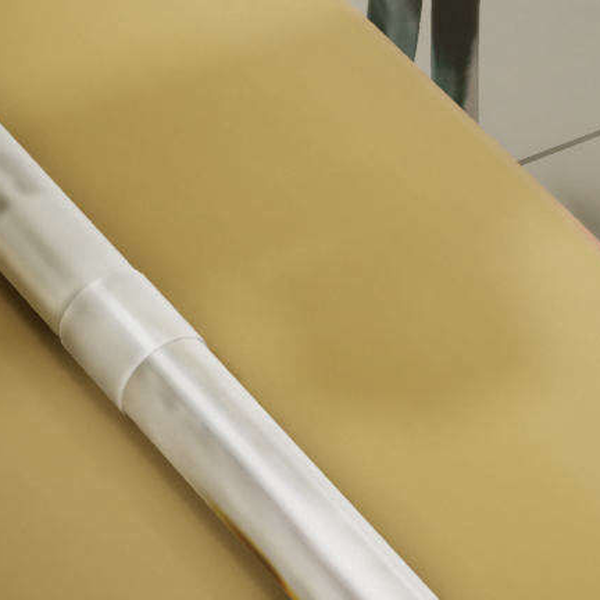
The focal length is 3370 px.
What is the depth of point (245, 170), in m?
0.536
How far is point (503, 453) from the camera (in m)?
0.500
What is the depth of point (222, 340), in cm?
50.7
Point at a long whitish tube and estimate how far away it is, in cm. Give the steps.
Location: (165, 402)
Edges: (77, 361), (156, 289)
Size in pixels = √((156 - 77)² + (361 - 289)²) = 107 px
Physical size ≈ 1.6 cm
Depth = focal length · physical size / size in pixels = 3370 · 1.6 / 107 = 50.4 cm
